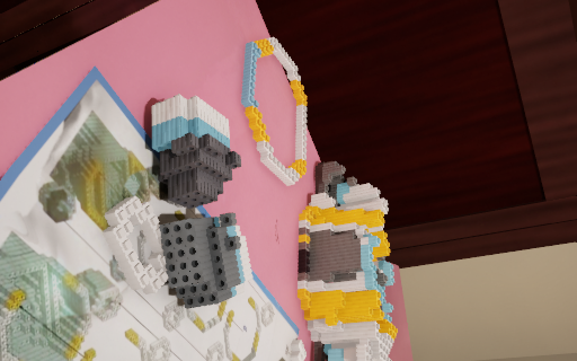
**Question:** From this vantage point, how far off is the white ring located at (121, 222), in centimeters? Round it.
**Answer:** 23 centimetres

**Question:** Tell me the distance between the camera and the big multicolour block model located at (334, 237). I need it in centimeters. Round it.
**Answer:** 39 centimetres

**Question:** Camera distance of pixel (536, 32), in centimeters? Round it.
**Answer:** 64 centimetres

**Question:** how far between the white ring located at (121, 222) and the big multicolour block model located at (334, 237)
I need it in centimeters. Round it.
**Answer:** 20 centimetres

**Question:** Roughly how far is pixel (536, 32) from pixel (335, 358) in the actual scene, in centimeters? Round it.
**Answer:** 47 centimetres

